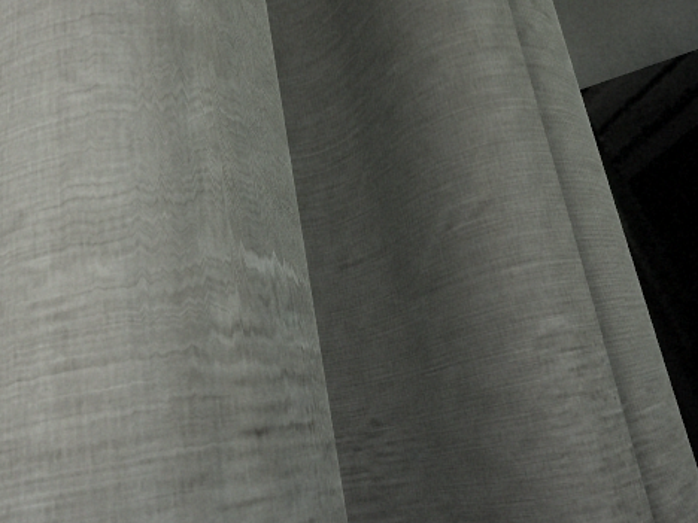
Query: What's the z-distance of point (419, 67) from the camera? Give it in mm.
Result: Depth: 267 mm.
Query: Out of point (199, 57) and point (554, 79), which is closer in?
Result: I'd say point (199, 57).
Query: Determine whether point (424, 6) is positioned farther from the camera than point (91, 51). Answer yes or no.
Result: Yes.
